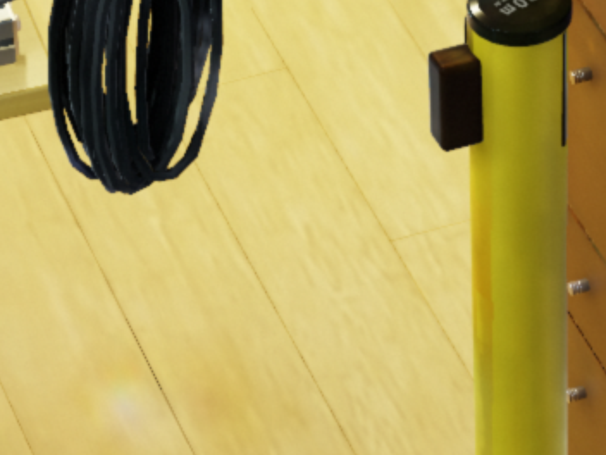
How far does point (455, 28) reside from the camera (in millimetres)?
4047

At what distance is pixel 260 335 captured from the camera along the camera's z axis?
369.8 centimetres

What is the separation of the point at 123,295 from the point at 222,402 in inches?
7.21

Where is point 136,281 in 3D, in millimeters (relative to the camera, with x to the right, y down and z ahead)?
(-160, 52, 3764)

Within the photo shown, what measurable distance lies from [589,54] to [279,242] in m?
0.780

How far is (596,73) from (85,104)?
100.1 centimetres

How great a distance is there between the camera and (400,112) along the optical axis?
155.29 inches

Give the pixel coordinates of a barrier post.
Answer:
[524,155]

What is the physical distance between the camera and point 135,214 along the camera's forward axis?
3.840m

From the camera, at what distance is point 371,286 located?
3744mm

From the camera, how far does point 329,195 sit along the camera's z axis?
385.0 cm

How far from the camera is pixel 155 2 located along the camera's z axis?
7.009ft

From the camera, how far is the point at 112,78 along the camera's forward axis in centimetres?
211.8

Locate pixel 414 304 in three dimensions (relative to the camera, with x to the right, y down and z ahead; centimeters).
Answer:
(10.6, 7.3, 372.3)
